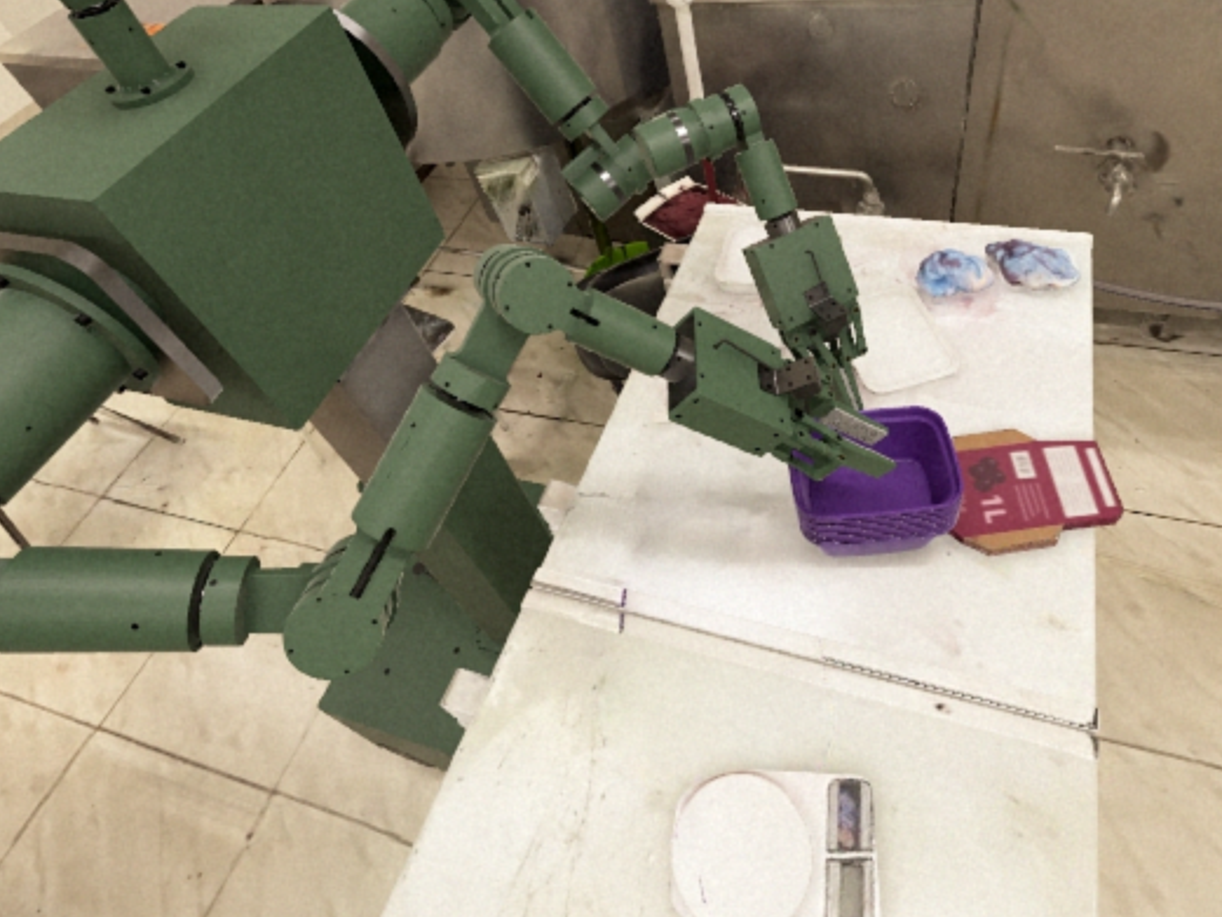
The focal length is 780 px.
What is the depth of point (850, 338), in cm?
86.8
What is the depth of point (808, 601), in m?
0.842
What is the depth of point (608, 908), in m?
0.685
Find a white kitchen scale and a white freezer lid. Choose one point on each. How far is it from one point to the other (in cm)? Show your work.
White kitchen scale: at (803, 887), depth ≈ 64.5 cm
White freezer lid: at (751, 566), depth ≈ 87.8 cm
Offset in the image plane ≈ 20.3 cm
Depth offset = 87.8 - 64.5 = 23.3 cm
Straight-line distance = sqrt(offset in the image plane^2 + depth offset^2) = sqrt(20.3^2 + 23.3^2) = 30.9 cm
